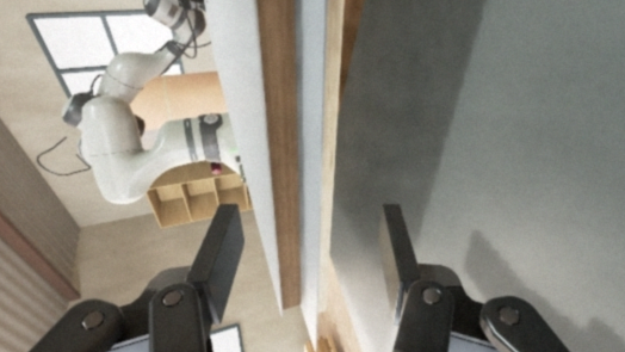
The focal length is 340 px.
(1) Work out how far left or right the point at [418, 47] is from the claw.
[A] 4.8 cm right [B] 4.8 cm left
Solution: [A]
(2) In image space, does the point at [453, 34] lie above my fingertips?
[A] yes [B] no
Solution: [A]
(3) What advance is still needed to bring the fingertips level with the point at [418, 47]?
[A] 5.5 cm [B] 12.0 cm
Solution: [A]
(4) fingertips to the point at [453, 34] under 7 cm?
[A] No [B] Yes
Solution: [A]
